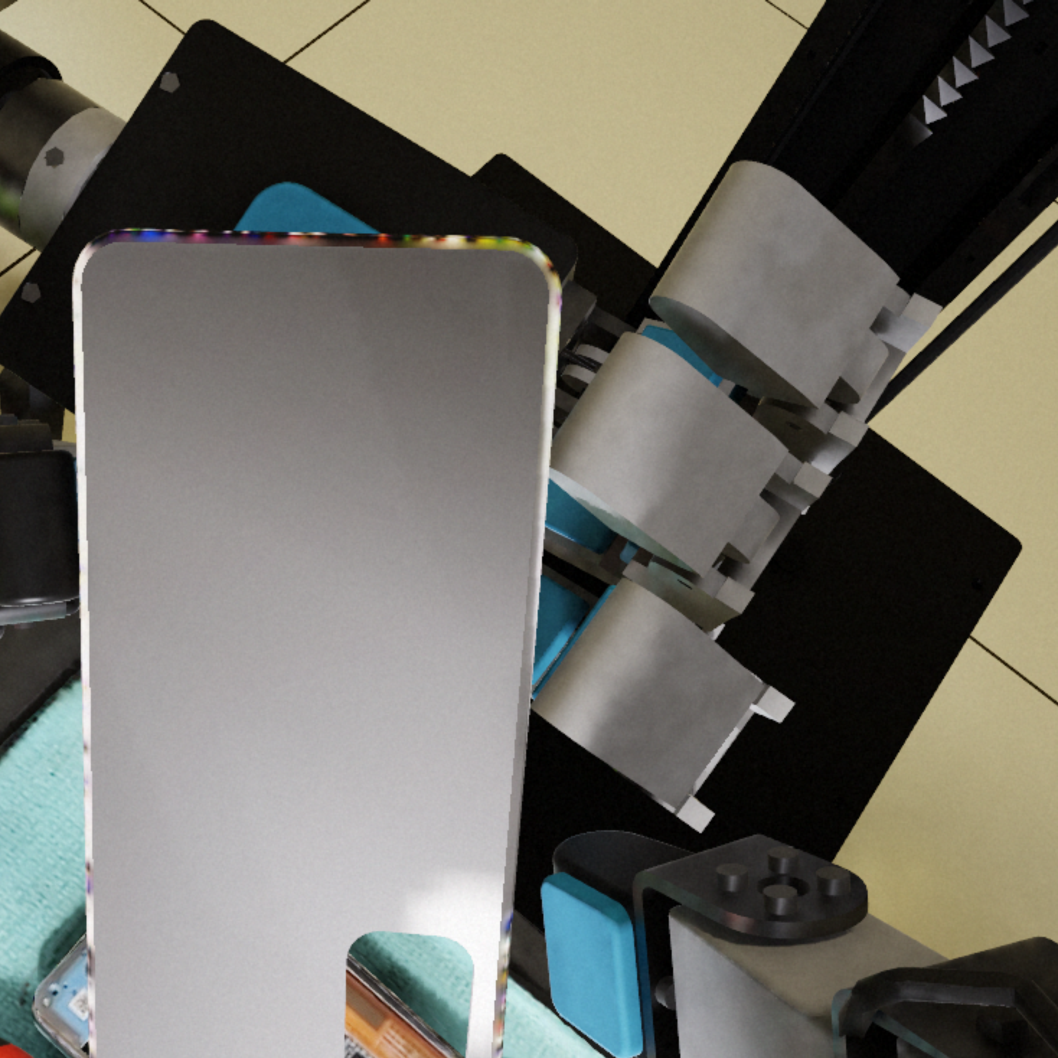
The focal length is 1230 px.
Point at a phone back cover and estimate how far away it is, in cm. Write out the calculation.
Pixel: (261, 796)
Endpoints: (82, 667), (532, 667)
Span in the image = 532 - 82 = 450 px
Physical span ~ 7.1 cm
Depth = focal length * physical span / span in the image = 1230 * 7.1 / 450 = 19.4 cm
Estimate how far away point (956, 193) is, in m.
0.62
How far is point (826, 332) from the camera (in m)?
0.19
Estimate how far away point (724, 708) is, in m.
0.19
